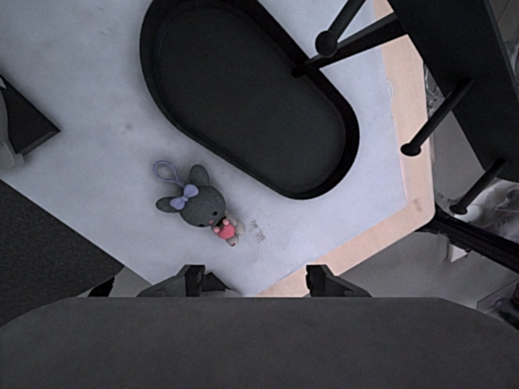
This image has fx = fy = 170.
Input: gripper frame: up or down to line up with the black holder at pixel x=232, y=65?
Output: Up
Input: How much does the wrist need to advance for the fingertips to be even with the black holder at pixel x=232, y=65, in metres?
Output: Roughly 0.100 metres
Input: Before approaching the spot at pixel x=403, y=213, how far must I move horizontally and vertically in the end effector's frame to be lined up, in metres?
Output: Right: 0.339 metres, then down: 0.017 metres
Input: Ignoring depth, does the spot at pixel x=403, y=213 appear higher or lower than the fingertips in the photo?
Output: Higher
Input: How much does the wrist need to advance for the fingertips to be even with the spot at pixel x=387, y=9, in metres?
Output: Roughly 0.143 metres
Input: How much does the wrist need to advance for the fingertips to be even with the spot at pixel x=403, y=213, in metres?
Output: Roughly 0.267 metres
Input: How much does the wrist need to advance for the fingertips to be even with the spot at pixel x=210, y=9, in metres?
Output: Roughly 0.083 metres
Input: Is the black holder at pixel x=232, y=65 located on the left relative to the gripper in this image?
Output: Yes
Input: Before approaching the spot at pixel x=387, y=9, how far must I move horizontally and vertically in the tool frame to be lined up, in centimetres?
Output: Right: 18.2 centimetres, then up: 30.4 centimetres
